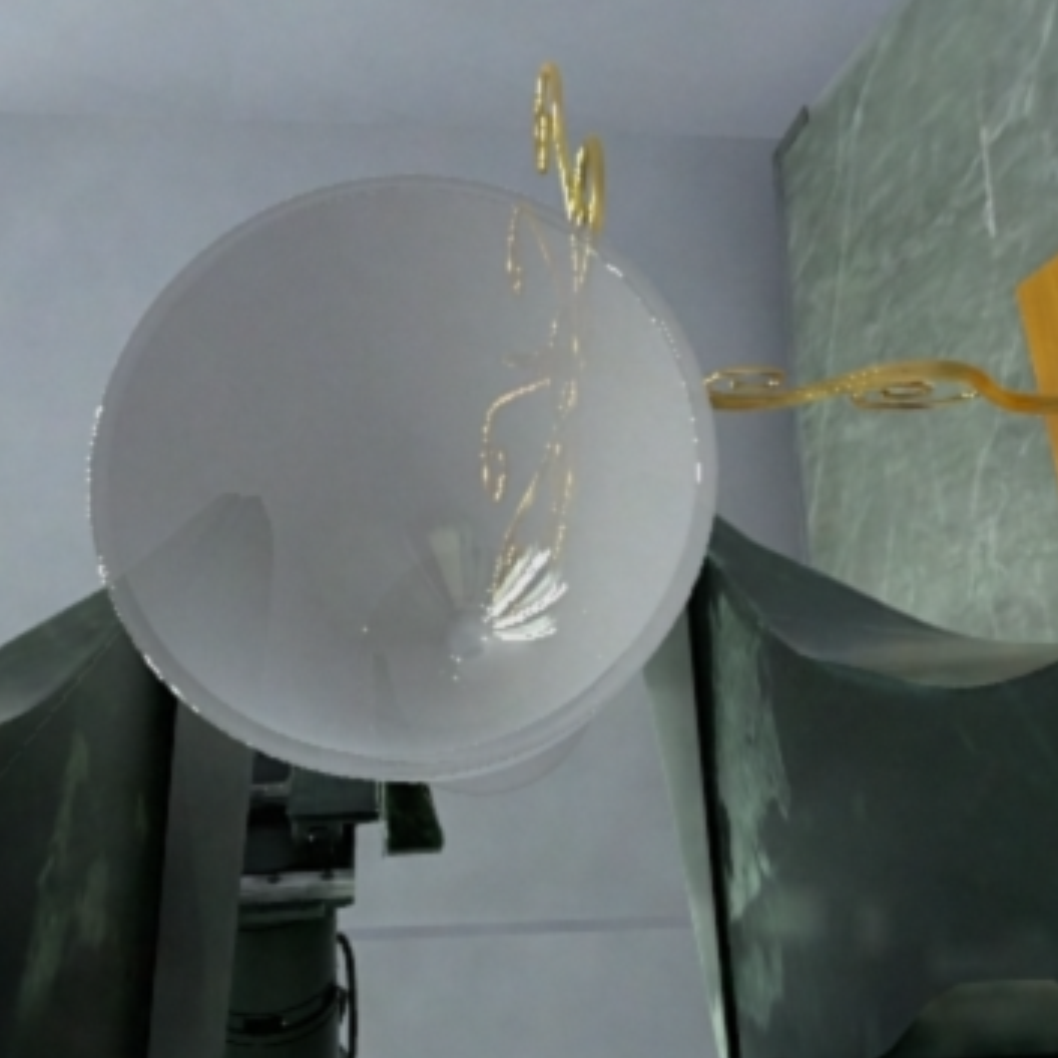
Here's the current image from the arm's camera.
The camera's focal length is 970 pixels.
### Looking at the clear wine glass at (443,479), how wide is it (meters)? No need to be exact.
I'd say 0.05 m.

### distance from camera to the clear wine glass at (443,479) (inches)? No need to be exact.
Approximately 7 in.

